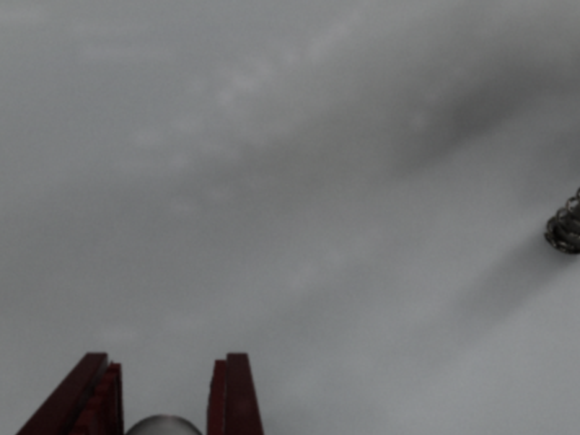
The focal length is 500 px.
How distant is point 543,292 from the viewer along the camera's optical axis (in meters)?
0.182

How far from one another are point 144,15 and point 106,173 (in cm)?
10.2

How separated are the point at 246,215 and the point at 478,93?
0.124 metres

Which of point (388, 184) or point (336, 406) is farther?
point (388, 184)

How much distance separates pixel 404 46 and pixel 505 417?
171 mm

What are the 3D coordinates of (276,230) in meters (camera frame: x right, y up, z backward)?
(-0.006, -0.005, -0.185)

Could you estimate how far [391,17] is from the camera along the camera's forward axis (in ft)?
0.865

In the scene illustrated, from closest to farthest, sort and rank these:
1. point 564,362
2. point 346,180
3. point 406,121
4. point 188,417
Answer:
point 188,417 < point 564,362 < point 346,180 < point 406,121

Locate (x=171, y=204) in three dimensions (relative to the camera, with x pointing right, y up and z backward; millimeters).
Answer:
(-45, 5, -187)

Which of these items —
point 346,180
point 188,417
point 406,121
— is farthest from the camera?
point 406,121

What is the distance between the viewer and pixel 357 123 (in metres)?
0.220

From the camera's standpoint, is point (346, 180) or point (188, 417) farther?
point (346, 180)

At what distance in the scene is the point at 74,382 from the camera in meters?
0.075

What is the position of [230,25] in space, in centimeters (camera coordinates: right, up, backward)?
(-3.0, 9.5, -25.0)

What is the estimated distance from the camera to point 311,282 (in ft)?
0.572

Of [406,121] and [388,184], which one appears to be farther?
[406,121]

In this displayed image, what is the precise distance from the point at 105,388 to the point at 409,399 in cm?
10.6

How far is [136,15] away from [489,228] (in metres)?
0.192

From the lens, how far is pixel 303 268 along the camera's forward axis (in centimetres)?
17.7

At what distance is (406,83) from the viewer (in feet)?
0.775

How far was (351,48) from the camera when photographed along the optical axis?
9.74 inches

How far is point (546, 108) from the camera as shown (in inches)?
9.23

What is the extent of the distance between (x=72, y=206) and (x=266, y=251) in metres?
0.075
